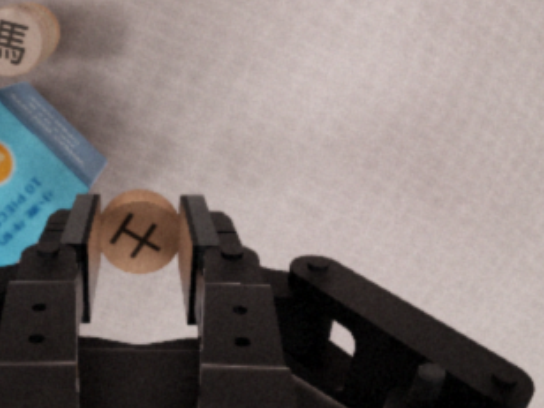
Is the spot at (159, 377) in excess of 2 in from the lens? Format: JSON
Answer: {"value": true}
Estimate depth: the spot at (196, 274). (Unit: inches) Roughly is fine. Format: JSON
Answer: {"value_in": 5}
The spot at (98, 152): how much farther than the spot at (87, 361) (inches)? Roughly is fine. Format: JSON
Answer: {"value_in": 5}
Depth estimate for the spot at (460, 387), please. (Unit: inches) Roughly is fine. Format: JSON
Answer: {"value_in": 3}
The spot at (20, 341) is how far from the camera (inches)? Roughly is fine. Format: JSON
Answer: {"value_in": 3}
